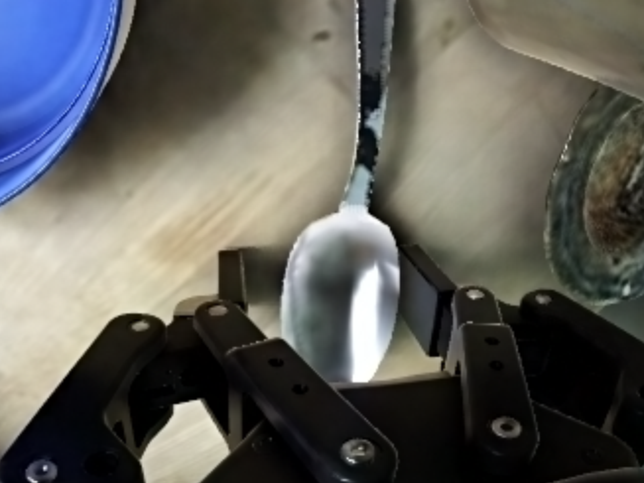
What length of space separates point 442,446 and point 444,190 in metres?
0.099

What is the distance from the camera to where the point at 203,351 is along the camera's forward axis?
115 mm

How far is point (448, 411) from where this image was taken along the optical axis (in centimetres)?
9.2

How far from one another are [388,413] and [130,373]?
0.051m

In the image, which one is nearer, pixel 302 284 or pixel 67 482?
pixel 67 482

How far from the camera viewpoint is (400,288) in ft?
0.554

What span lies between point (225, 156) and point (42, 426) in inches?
3.68

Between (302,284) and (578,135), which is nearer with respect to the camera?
(578,135)

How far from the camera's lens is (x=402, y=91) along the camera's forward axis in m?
0.147

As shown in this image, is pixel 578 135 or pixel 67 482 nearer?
pixel 67 482

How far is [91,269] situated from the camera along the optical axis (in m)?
0.156

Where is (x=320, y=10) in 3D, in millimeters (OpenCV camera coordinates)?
(1, -62, 131)

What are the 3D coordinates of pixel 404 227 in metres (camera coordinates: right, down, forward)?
(0.028, -0.004, 0.170)

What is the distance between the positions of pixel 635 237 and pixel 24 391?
0.249 m

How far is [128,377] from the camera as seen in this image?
0.315 ft

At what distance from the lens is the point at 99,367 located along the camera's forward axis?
0.094 m

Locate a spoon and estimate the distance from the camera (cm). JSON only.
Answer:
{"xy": [329, 275], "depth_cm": 16.9}

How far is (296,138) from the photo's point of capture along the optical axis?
148mm
